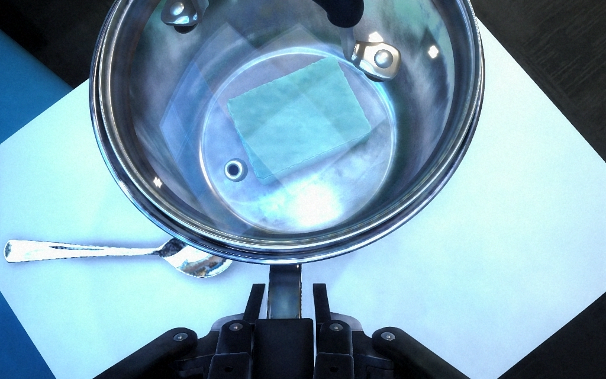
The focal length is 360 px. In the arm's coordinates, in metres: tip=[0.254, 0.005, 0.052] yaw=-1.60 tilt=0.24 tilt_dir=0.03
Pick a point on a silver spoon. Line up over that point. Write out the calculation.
Silver spoon: pixel (177, 254)
Spot straight below the gripper: (295, 275)
Gap right in the image: about -0.086 m
Gap up in the image: about 0.014 m
Image right, in the arm's axes = (cos(yaw), sin(yaw)) = (cos(-1.60), sin(-1.60)) = (-0.029, -1.000)
Image up, in the arm's axes = (-sin(yaw), cos(yaw)) = (1.000, -0.029)
Move = gap right * image right + gap up * image up = -0.086 * (-0.029, -1.000) + 0.014 * (1.000, -0.029) = (0.016, 0.086) m
Goal = tip + move = (0.254, 0.005) + (0.016, 0.086) = (0.270, 0.091) m
Distance to move = sqrt(0.016^2 + 0.086^2) = 0.087 m
Lined up before the move (within 0.02 m)? 0.087 >= 0.02, so no
